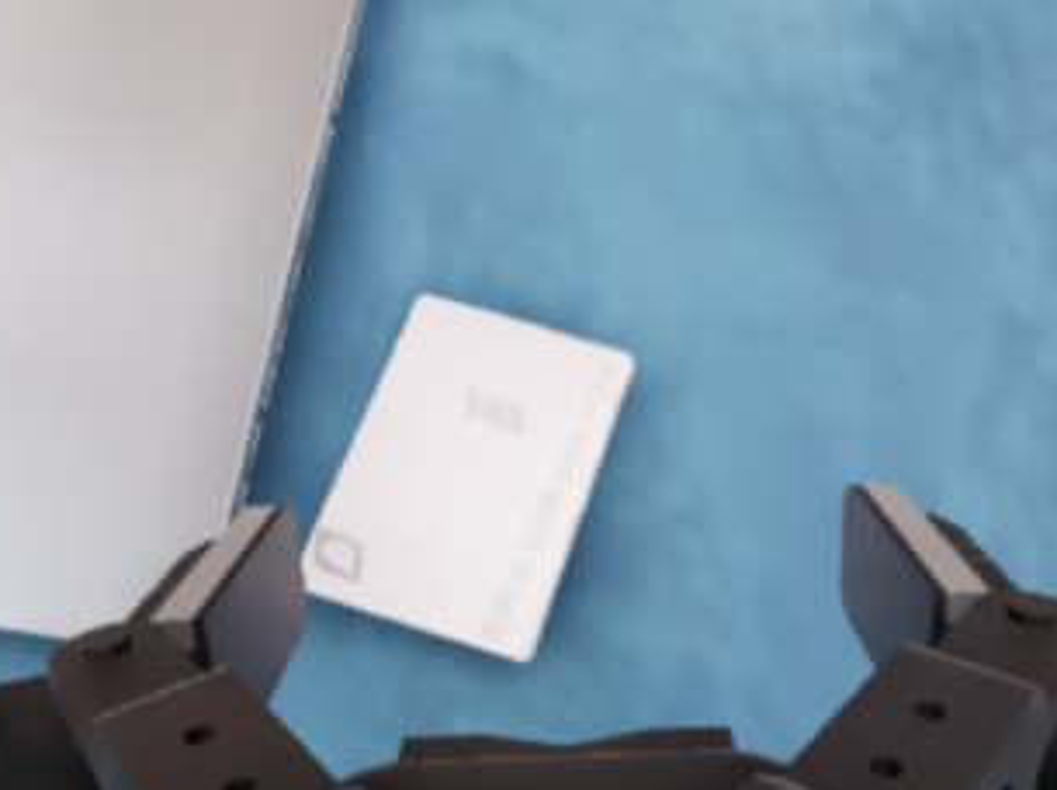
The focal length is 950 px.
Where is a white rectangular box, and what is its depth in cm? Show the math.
Position in the image: (427, 542)
Endpoints: (411, 623), (518, 318)
Apparent size = √((518 - 411)² + (623 - 318)²) = 323 px
Actual size ≈ 7.2 cm
Depth = focal length · actual size / apparent size = 950 · 7.2 / 323 = 21.2 cm
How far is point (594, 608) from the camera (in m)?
0.226
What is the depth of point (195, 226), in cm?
23.3
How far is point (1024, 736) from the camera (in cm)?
8.1
